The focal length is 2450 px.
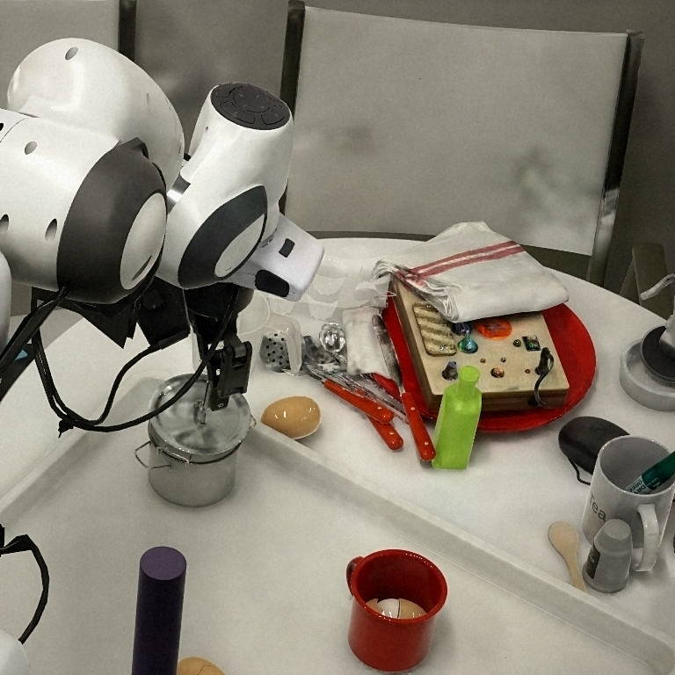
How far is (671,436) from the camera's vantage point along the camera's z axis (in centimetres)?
260.3

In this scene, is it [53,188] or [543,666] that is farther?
[543,666]

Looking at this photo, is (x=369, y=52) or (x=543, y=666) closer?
(x=543, y=666)

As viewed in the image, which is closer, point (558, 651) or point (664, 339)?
point (558, 651)

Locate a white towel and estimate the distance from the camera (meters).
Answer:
(468, 287), 2.587 meters

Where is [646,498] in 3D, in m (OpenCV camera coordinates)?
(0.302, 0.158, 2.400)

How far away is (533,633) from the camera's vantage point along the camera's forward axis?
237.4cm

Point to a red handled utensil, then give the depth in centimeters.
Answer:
[380,411], 254.8 centimeters

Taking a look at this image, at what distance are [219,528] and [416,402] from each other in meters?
0.277

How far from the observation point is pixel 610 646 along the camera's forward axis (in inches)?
93.38

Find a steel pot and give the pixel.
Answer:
(183, 485)

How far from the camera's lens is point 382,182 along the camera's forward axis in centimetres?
316.3

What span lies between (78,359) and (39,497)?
215 millimetres

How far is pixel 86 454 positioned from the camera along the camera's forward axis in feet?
8.137

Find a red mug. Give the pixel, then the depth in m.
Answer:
[398, 654], 2.296 m

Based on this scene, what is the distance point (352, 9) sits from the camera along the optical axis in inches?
125.03

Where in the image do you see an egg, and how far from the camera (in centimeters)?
(290, 411), 251.0 centimeters

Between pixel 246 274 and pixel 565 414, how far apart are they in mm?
598

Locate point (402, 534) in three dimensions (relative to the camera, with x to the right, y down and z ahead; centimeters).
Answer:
(6.5, 19.7, 245.0)

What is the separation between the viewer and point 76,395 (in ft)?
8.377

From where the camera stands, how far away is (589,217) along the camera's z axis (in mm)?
3187

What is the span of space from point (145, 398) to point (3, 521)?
232 millimetres
